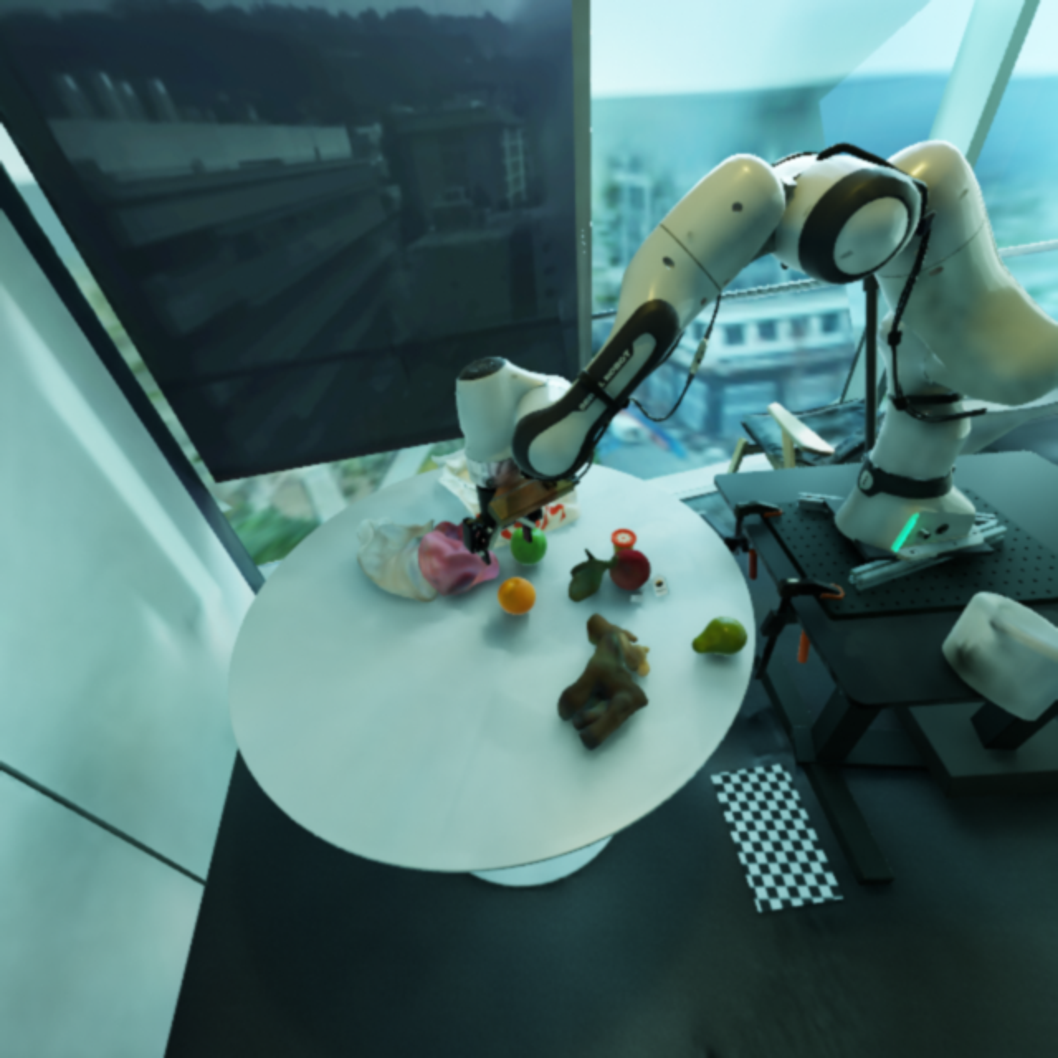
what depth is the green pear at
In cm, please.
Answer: about 76.3 centimetres
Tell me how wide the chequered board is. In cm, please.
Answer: about 21.4 centimetres
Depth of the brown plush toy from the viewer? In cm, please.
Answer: about 72.7 centimetres
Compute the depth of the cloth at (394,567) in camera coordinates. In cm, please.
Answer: about 96.8 centimetres
